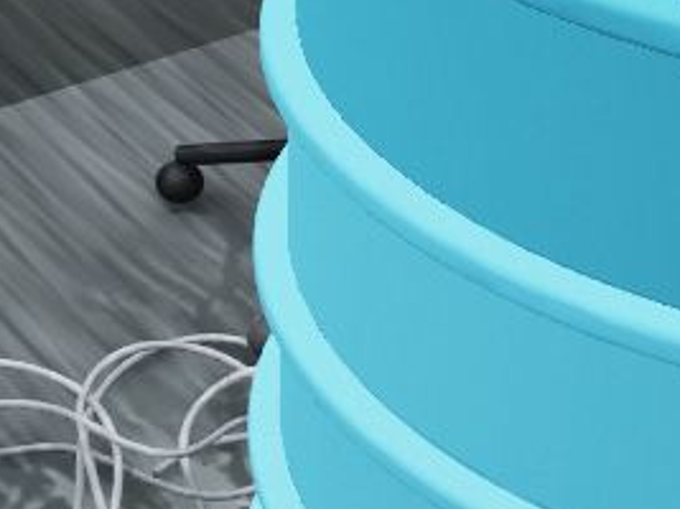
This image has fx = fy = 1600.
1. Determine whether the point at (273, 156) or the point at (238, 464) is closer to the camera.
The point at (238, 464)
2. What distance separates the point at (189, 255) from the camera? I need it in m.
2.12 m
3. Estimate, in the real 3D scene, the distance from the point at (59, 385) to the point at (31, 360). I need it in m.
0.06 m
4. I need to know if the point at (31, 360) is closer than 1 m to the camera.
No
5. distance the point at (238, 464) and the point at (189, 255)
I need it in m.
0.41 m
